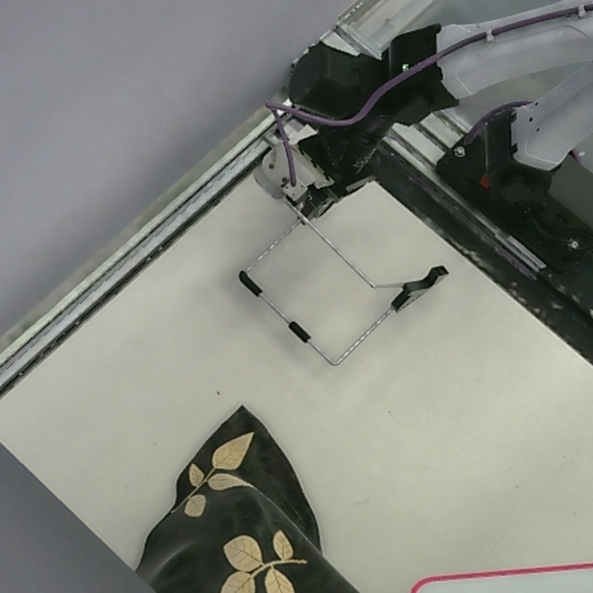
Query: What depth would a depth sensor at the camera report for the surface at x=471, y=414? (Unit: metres) A rough figure will do.
Result: 2.0 m
Query: Give me the range from the camera to the metal stand at x=399, y=301. (Unit: metres) A rough figure will do.
Result: 2.0 m
Query: Estimate depth: the surface at x=320, y=272. (Unit: metres) A rough figure will do.
Result: 2.0 m
Query: Which is the far one, the surface at x=264, y=533 or the surface at x=16, y=536?
Result: The surface at x=264, y=533
Query: Tell me how far into the scene the surface at x=196, y=524 sits, measured from the camera. (Unit: metres) A rough figure will do.
Result: 1.8 m
Query: The surface at x=59, y=586 and the surface at x=537, y=491: which one is nearer to the camera?
Result: The surface at x=59, y=586
